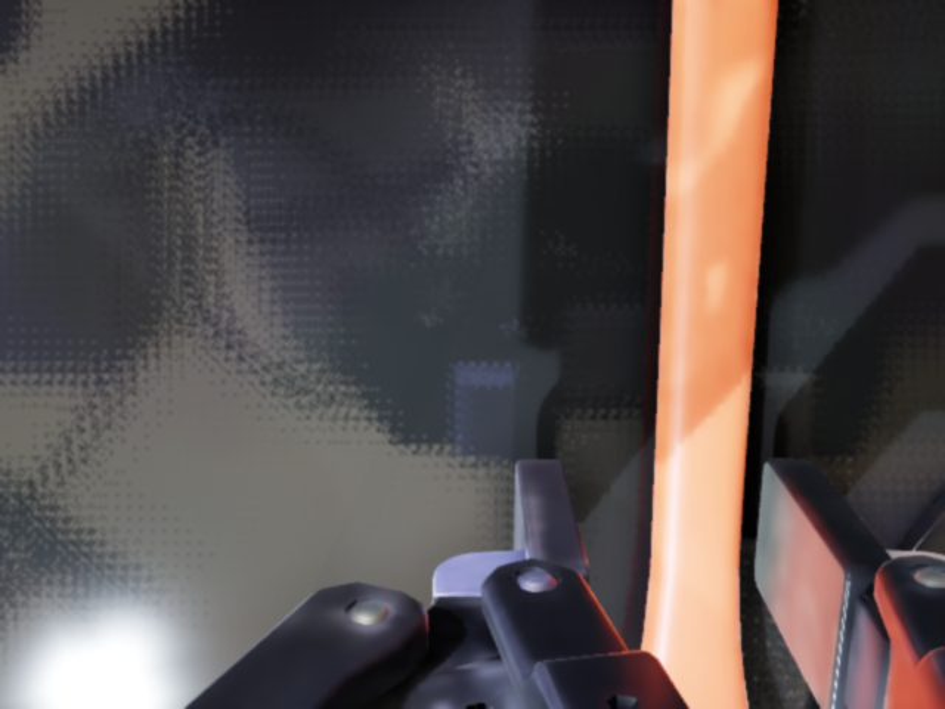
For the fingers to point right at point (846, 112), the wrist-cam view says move up.
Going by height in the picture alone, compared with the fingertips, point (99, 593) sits lower.
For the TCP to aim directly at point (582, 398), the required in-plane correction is 1.2 cm to the left and 1.7 cm up.
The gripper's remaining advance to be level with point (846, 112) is 0.5 cm.
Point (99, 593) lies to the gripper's left.
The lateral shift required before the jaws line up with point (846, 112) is 2.5 cm to the right.
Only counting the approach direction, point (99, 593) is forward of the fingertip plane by 0.9 cm.
